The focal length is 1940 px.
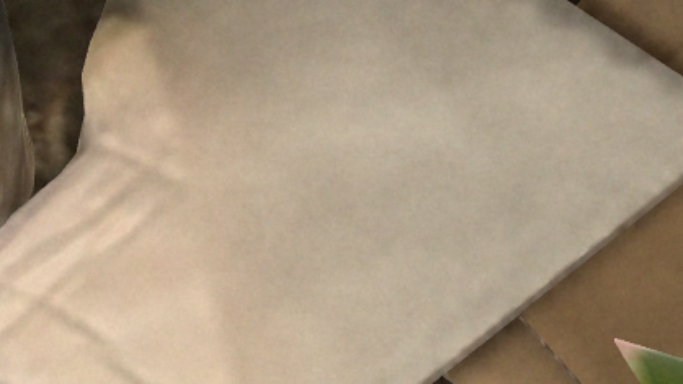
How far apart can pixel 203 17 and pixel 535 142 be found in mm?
120

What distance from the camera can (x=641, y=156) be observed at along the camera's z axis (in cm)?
59.2

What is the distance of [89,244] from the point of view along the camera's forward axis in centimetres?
58.3

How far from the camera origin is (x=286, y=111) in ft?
2.001

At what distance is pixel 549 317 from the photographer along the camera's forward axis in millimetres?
564

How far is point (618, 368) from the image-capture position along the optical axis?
0.550 m

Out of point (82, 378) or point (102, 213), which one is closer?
point (82, 378)

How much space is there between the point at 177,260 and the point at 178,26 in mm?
95

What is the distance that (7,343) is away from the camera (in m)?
0.560

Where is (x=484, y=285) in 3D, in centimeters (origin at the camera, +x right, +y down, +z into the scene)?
(4.2, 2.7, 56.4)

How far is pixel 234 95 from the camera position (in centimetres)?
61.5

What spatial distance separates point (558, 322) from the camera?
1.845 feet

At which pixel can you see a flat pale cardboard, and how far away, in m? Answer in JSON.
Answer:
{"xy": [335, 265], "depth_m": 0.571}

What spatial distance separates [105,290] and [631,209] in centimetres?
15.8

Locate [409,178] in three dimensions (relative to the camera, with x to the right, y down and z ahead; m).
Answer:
(0.021, -0.004, 0.591)

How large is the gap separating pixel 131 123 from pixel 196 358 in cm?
9.3

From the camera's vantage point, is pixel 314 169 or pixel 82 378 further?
pixel 314 169
